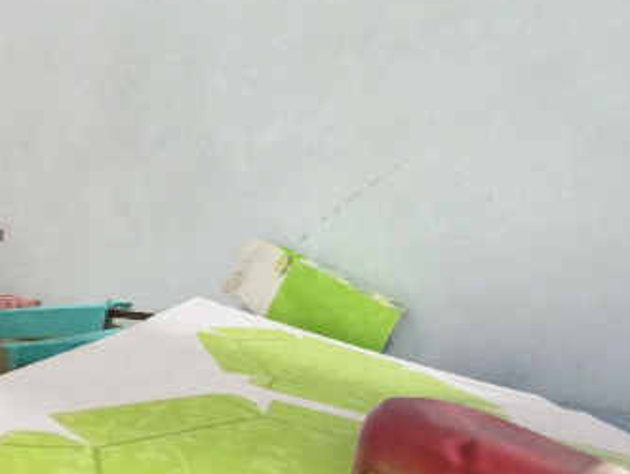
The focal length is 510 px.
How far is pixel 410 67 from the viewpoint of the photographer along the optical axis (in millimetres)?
401

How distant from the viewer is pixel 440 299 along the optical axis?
0.370 m

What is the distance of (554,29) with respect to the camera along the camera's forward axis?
0.383m

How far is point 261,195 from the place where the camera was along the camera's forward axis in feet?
1.351

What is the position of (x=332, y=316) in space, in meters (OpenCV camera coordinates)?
(0.008, 0.056, 0.336)

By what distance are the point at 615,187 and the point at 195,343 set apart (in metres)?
0.290

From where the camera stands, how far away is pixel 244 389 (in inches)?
6.25

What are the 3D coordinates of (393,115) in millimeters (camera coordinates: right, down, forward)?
(50, -80, 398)

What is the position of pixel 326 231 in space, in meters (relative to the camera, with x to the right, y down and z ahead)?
(0.004, 0.001, 0.396)

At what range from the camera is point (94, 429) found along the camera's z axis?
101mm

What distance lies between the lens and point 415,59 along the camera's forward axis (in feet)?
1.315

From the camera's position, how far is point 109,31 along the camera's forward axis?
1.528ft

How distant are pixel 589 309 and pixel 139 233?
340mm

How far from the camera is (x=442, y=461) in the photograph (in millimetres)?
69
